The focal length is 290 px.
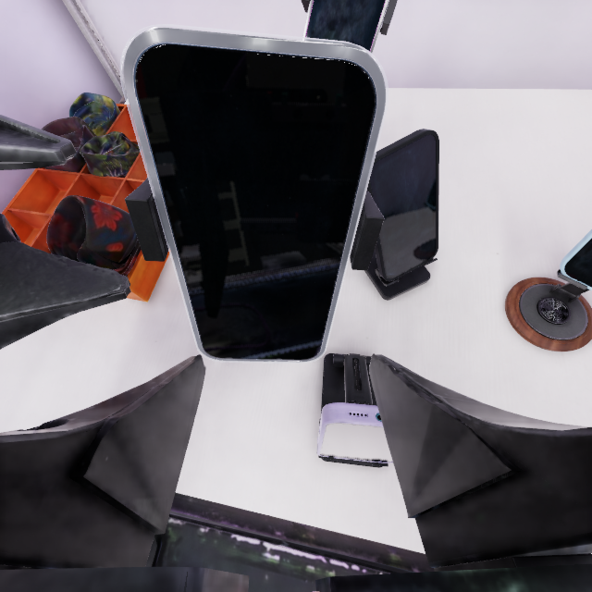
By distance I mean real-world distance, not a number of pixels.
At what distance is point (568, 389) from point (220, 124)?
424 mm

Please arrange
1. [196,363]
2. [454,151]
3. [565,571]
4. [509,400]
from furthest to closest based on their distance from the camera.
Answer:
[454,151] > [509,400] > [196,363] > [565,571]

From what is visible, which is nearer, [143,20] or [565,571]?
[565,571]

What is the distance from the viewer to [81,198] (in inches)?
13.33

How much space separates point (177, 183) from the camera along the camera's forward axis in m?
0.099

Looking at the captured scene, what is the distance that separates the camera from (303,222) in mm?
111

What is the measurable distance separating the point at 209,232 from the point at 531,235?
46.0 centimetres

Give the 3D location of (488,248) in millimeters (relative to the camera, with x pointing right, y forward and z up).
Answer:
(265, 393, 65)

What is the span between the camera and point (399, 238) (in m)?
0.310

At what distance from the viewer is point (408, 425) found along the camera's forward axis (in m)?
0.104

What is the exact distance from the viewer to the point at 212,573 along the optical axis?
29 millimetres

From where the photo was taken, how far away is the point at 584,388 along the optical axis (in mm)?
314

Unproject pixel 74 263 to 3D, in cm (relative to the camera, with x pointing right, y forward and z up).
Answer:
(-12.4, 16.0, 1.8)

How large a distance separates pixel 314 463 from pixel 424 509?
242 millimetres

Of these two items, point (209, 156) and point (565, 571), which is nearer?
point (565, 571)

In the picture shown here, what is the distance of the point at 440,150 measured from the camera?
474 mm

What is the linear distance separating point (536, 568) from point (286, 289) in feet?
0.366
